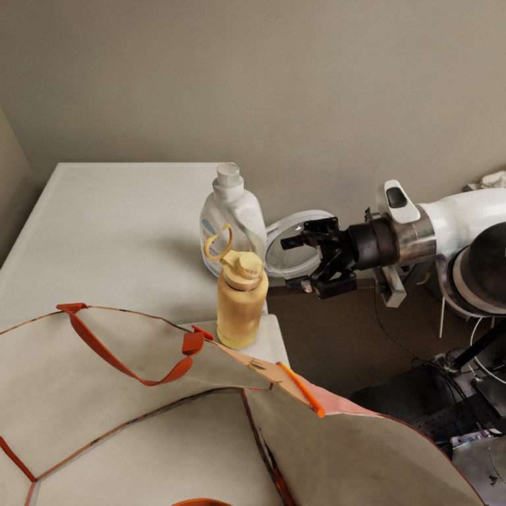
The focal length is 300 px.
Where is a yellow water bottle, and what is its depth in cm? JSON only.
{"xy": [232, 328], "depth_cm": 58.2}
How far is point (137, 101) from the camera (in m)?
1.112
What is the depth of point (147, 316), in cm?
37.6
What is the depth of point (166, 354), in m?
0.431
